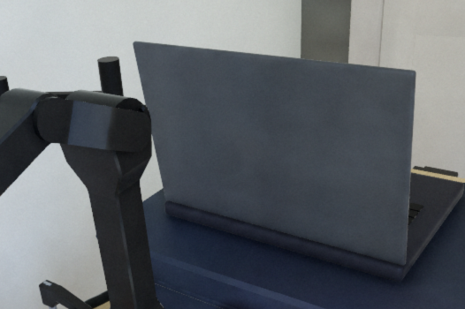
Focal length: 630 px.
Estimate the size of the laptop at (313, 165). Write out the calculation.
Actual size ≈ 43.4 cm
Endpoints: (154, 149), (455, 181)
Size in pixels = √((455 - 154)² + (181 - 149)²) = 303 px
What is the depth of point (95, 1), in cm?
139.3
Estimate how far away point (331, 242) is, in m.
0.775
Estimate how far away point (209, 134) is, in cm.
79.7
